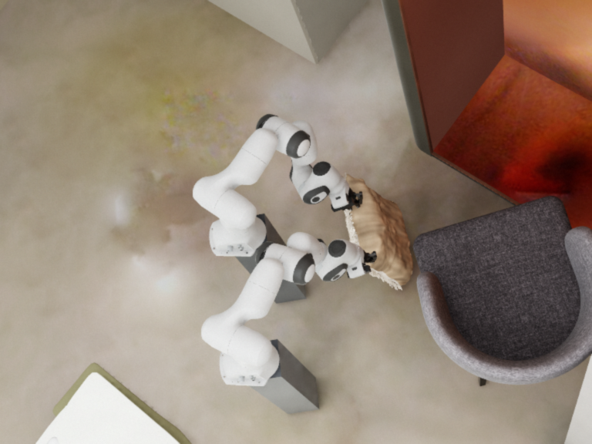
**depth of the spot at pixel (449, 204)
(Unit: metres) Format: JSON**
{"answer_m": 4.52}

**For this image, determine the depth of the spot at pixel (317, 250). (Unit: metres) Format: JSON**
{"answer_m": 3.57}

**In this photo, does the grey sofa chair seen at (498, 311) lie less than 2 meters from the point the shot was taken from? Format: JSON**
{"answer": false}

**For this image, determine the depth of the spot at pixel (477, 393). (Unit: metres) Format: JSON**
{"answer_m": 4.22}

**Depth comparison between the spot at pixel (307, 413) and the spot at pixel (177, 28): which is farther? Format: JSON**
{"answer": "spot at pixel (177, 28)"}

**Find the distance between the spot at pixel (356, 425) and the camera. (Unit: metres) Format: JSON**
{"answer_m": 4.28}

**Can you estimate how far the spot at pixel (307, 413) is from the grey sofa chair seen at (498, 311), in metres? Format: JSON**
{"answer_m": 1.00}

